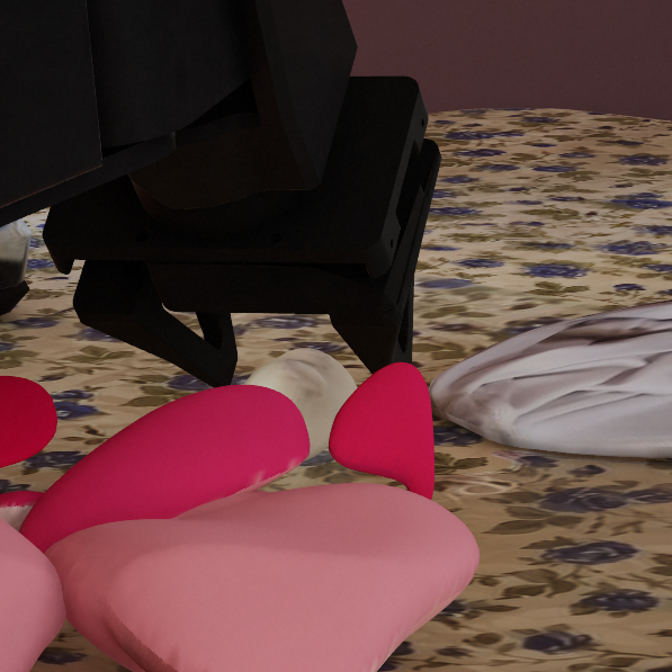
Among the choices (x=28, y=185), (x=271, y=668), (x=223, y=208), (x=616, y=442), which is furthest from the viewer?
(x=616, y=442)

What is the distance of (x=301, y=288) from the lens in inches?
41.56

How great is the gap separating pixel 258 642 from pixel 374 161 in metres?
0.245

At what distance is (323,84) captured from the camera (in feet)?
3.367

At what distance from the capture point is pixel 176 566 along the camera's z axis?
2.794 ft

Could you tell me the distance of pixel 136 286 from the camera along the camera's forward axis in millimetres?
1084

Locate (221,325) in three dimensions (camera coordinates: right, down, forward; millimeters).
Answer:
(-35, -3, 1140)

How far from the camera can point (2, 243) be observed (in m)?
1.364

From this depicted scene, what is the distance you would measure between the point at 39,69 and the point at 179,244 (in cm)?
15.8

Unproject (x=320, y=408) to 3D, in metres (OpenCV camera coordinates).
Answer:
(-0.005, 0.022, 1.132)

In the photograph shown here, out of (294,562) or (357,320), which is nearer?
(294,562)

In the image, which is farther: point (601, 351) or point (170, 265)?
point (601, 351)

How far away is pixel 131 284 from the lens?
42.73 inches

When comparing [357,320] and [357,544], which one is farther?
[357,320]

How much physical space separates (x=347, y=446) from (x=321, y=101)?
135 millimetres

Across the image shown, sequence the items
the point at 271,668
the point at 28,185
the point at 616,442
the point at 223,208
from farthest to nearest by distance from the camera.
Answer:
the point at 616,442 → the point at 223,208 → the point at 28,185 → the point at 271,668

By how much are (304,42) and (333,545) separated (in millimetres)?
191

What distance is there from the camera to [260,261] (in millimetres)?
1047

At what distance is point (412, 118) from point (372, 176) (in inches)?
0.92

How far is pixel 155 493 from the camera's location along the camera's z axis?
915 millimetres

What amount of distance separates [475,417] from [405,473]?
24.9 centimetres

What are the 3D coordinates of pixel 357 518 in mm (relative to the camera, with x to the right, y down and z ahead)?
(5, 44, 890)

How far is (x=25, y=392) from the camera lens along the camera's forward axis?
92.2cm
